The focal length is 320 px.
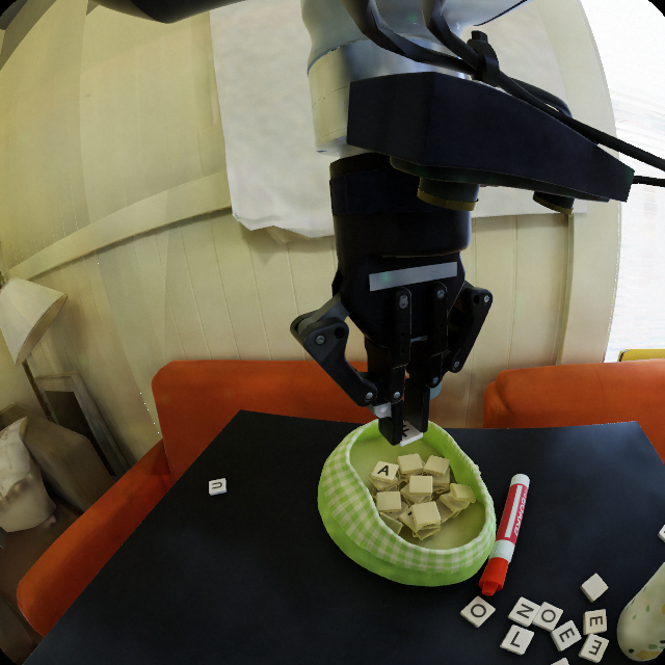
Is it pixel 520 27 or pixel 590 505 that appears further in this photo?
pixel 520 27

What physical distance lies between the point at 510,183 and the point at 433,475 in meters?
0.228

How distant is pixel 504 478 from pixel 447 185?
29.1cm

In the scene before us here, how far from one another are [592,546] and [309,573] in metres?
0.238

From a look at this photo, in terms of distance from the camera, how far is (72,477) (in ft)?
2.016

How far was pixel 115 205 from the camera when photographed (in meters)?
0.619

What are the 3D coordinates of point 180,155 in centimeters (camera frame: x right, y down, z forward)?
(-32.2, -37.4, 54.2)

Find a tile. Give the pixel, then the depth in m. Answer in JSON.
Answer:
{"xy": [416, 488], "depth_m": 0.218}

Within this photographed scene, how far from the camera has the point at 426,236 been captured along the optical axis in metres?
0.129

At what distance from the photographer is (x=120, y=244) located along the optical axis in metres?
0.660

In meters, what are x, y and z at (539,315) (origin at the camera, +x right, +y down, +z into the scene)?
(0.396, -0.033, 0.515)

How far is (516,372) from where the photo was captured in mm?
502

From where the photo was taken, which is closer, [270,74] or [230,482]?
[230,482]

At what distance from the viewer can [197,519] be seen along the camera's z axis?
9.88 inches

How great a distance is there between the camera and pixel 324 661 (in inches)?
4.96

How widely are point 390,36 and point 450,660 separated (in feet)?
0.927

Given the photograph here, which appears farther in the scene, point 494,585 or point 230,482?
point 230,482

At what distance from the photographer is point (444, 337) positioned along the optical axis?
0.576 feet
